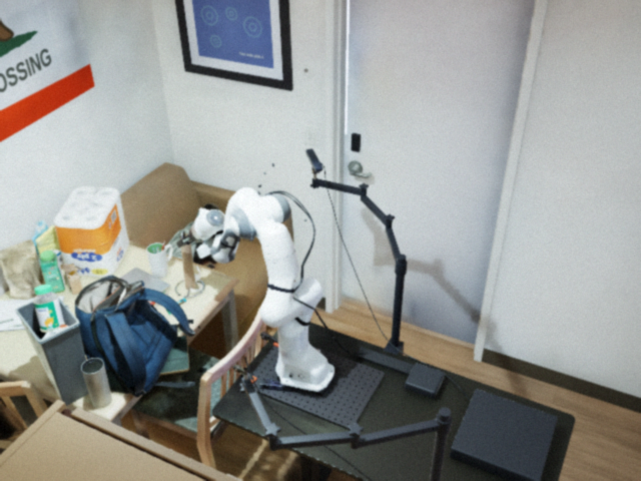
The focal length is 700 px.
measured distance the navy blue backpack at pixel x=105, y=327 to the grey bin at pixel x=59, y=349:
0.18 m
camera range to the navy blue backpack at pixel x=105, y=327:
2.55 m
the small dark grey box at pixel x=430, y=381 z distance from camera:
2.63 m
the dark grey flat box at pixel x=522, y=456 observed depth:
2.34 m
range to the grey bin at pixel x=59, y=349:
2.45 m
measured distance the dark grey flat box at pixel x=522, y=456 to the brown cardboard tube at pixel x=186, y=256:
1.57 m
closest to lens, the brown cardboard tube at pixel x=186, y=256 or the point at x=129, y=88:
The brown cardboard tube at pixel x=186, y=256
